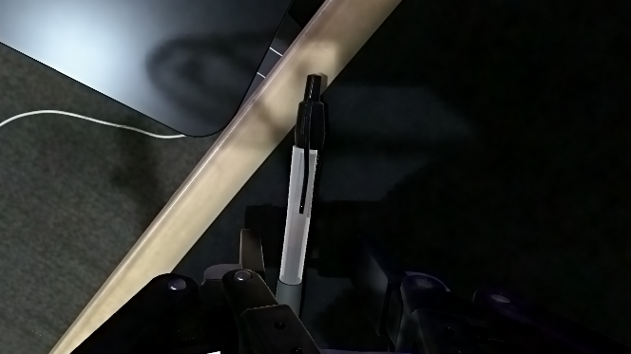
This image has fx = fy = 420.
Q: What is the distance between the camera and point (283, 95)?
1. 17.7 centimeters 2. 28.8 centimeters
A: 1.
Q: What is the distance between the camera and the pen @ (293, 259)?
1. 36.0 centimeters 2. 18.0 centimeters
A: 2.
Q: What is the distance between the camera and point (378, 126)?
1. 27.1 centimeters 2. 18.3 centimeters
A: 2.
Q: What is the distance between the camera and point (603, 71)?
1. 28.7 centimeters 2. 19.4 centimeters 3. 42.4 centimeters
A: 2.
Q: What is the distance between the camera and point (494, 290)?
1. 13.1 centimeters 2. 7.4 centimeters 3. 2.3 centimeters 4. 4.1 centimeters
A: 1.
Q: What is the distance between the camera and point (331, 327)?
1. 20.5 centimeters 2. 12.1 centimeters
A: 1.
